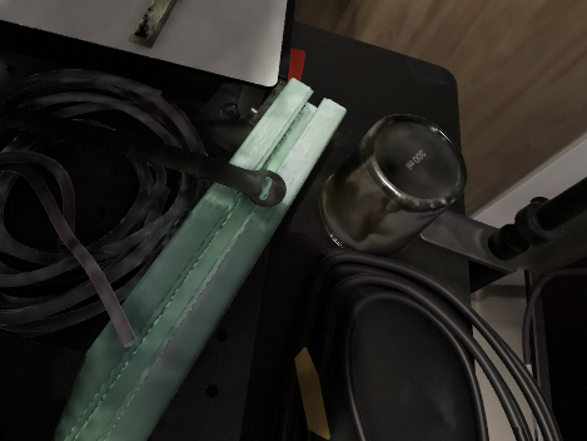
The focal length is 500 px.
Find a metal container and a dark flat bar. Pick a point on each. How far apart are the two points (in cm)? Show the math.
Metal container: pixel (411, 159), depth ≈ 26.8 cm
Dark flat bar: pixel (130, 142), depth ≈ 25.3 cm
Difference across the image ≈ 14.5 cm
Depth difference = 26.8 - 25.3 = 1.5 cm
Distance = √(difference across the image² + depth difference²) = √(14.5² + 1.5²) = 14.6 cm
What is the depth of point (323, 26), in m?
0.831
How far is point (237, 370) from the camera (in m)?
0.246
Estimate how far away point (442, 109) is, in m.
0.392
